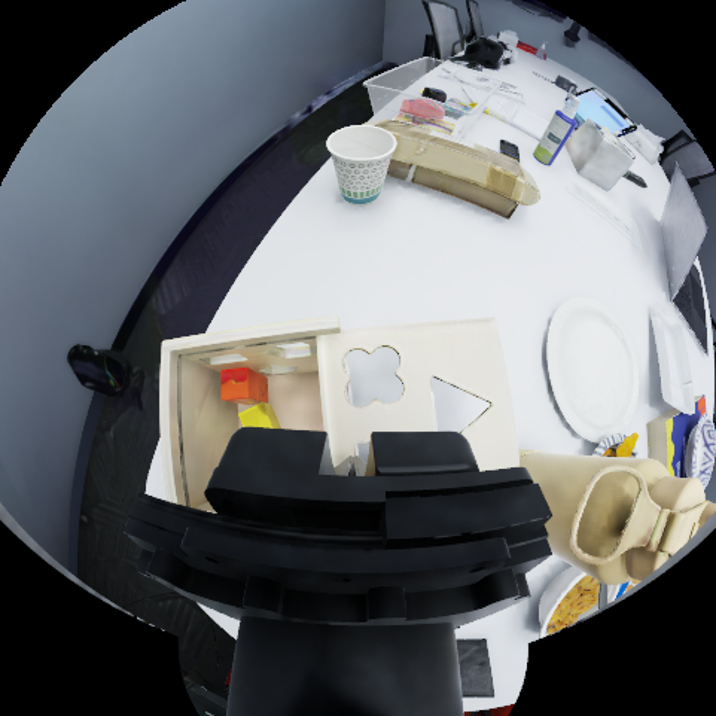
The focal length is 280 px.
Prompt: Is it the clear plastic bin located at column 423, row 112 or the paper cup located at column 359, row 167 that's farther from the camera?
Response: That would be the clear plastic bin.

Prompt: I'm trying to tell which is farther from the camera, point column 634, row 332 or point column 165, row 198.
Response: Point column 165, row 198, by depth.

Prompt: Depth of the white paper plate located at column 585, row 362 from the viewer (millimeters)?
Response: That's 307 mm.

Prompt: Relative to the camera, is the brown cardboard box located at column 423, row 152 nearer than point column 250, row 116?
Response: yes

